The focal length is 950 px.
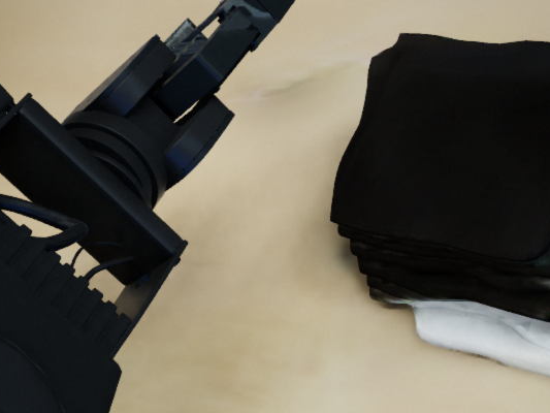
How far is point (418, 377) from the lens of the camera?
0.647 m

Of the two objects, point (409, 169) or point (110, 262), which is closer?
point (110, 262)

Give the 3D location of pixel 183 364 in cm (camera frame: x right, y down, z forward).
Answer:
(-6.8, 11.7, 70.2)

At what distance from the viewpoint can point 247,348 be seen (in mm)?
697

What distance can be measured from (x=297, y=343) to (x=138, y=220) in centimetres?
30.5

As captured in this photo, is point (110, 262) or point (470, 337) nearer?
point (110, 262)

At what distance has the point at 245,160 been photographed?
82.1 centimetres

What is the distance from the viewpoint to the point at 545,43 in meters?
0.655

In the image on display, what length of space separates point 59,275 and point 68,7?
0.727m

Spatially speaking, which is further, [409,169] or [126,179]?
[409,169]

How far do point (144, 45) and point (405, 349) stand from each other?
0.328 metres

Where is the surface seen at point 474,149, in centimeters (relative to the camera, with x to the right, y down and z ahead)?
(13.1, -3.8, 62.6)

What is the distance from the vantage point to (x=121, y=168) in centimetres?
40.8

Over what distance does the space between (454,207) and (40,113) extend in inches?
11.64

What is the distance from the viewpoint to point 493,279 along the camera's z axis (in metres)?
0.600

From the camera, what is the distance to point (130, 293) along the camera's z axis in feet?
1.386

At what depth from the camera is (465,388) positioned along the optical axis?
0.633 meters
